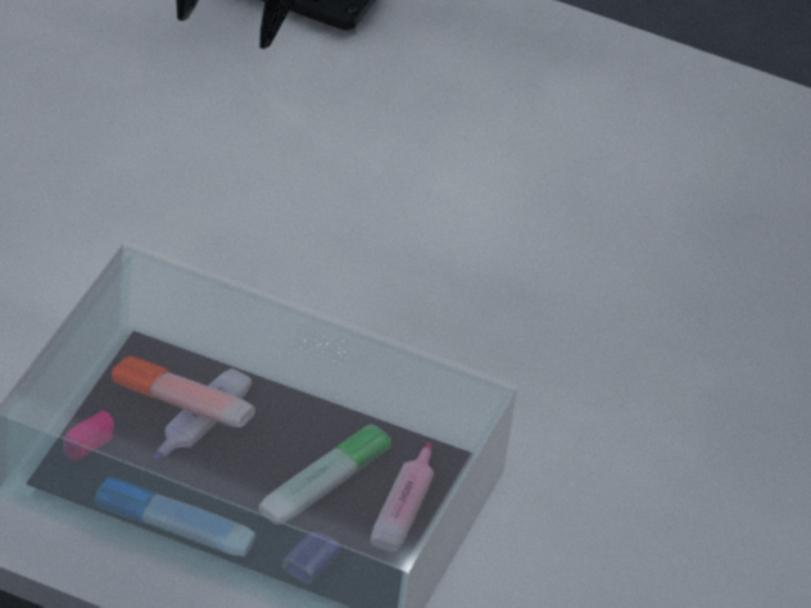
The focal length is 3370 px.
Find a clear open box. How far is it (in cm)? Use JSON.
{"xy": [172, 426], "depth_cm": 237.7}
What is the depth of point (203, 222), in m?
2.67
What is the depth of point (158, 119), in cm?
275.4
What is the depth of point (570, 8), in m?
2.92
